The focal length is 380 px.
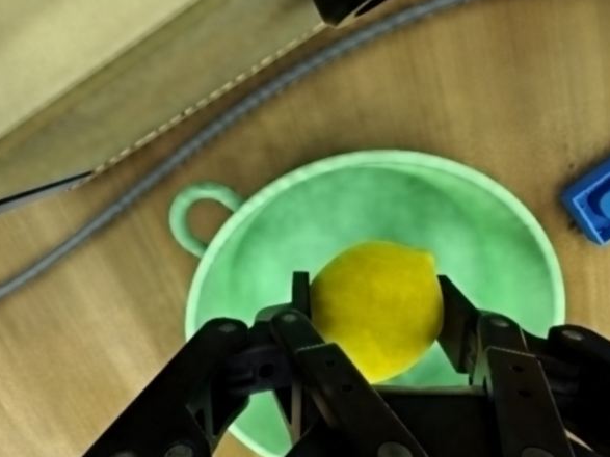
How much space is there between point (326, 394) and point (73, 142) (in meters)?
0.095

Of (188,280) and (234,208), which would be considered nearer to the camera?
(234,208)

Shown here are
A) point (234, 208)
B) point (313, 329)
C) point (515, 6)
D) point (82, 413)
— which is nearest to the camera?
point (313, 329)

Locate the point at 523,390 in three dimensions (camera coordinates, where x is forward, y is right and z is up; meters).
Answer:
(0.085, 0.047, -0.035)

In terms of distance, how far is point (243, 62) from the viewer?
14.2 cm

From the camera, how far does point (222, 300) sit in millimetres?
186

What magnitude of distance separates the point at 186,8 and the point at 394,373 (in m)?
0.133

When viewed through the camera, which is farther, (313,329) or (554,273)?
(554,273)

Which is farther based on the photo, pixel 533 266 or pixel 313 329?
pixel 533 266

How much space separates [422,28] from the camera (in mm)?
172

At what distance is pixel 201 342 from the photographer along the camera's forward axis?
0.104 m

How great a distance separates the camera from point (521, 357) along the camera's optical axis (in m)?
0.096

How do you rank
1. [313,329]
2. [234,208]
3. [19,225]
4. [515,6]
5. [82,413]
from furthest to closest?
[82,413] → [19,225] → [515,6] → [234,208] → [313,329]

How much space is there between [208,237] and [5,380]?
0.513ft

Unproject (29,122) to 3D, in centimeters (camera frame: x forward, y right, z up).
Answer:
(6.6, -4.9, 1.9)

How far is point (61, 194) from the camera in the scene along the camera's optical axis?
18.9cm

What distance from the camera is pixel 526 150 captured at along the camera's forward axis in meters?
0.191

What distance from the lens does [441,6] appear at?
0.165m

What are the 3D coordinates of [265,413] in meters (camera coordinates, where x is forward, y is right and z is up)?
(0.189, -0.020, -0.092)

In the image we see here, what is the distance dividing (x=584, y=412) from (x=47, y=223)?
0.237 meters

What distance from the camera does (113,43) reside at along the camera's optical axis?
0.061m

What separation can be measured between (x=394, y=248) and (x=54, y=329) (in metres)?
0.196

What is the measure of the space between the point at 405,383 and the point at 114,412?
0.581ft
